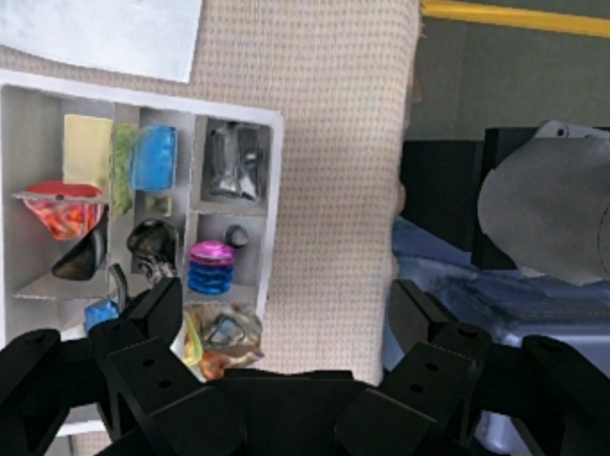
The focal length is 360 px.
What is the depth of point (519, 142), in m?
0.409
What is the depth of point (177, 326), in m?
0.143
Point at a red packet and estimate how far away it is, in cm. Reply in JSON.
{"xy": [56, 215], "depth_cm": 20.4}
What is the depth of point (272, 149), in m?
0.218
